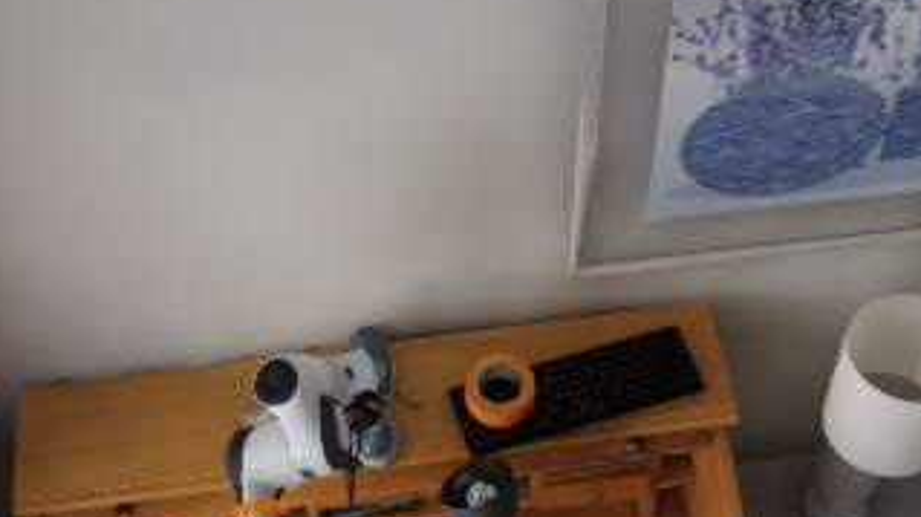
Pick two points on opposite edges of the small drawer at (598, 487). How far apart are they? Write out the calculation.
Actual size ~ 19.8 cm
Opposite edges: (540, 495), (646, 481)
Size in pixels = sqrt((646 - 540)**2 + (495 - 481)**2) = 107 px
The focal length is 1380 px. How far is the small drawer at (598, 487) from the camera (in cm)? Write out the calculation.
Depth = focal length * actual size / size in pixels = 1380 * 19.8 / 107 = 255.4 cm
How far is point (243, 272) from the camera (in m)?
2.31
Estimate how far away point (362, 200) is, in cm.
220.6
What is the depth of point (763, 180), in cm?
228.2
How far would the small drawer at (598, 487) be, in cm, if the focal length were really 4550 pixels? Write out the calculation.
Depth = focal length * actual size / size in pixels = 4550 * 19.8 / 107 = 842.0 cm
